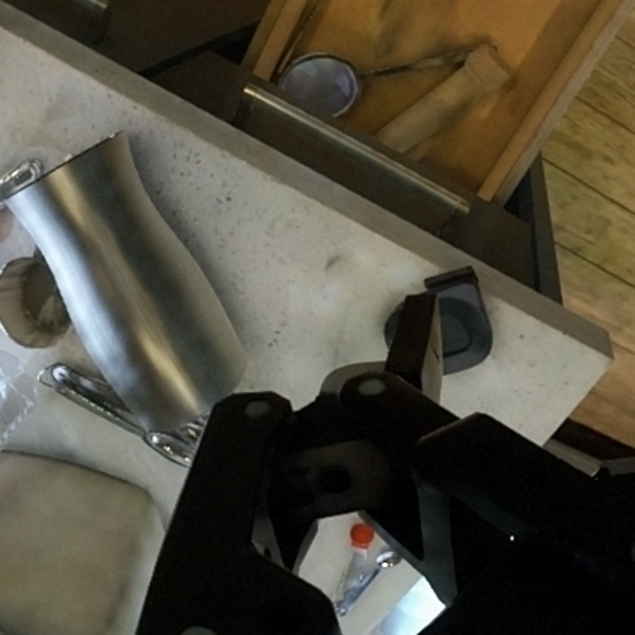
Prompt: nearer the camera? the silver metal container at (171, 326) or the spot at pixel (465, 602)
Answer in a sentence.
Response: Checking the silver metal container at (171, 326) against the spot at pixel (465, 602), the one with less depth is the spot at pixel (465, 602).

Prompt: how far away is the spot at pixel (107, 6) from the spot at pixel (12, 100)
Use inches. Answer in a sentence.
Response: A straight line from the spot at pixel (12, 100) to the spot at pixel (107, 6) would be 3.7 inches long.

Prompt: Is the spot at pixel (107, 6) nearer to the camera than the spot at pixel (145, 303), or the other way round? Answer in a sentence.
Response: Of the spot at pixel (107, 6) and the spot at pixel (145, 303), the one nearer the lens is the spot at pixel (145, 303).

Prompt: Tell me the distance between the camera and the spot at pixel (12, 100). Use inches. Answer in a sentence.
Response: The distance between the lens and the spot at pixel (12, 100) is 16.2 inches.

Prompt: I want the one farther from the camera, the spot at pixel (512, 239) or the spot at pixel (478, 576). Answer in a sentence.
Response: Of the spot at pixel (512, 239) and the spot at pixel (478, 576), the one with the larger depth is the spot at pixel (512, 239).

Prompt: Depth of the spot at pixel (585, 347) from the viewer? Use inches. Answer in a sentence.
Response: As far as I can tell, the spot at pixel (585, 347) is 15.8 inches from the camera.

